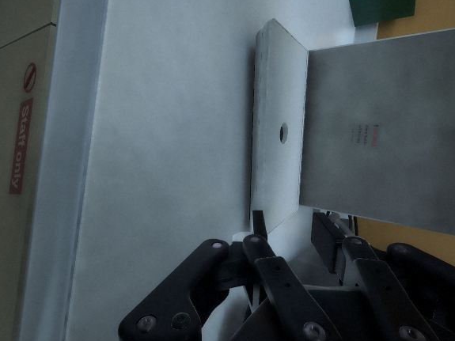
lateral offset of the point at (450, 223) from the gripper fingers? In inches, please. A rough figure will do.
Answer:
Right by 6 in
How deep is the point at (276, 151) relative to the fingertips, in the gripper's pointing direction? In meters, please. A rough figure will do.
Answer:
Around 0.06 m
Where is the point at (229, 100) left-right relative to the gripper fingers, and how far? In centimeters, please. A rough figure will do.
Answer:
Left by 4 cm
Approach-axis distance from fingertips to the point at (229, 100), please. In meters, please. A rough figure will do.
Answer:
Around 0.04 m
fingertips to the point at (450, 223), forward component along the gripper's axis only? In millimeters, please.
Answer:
Around 47 mm
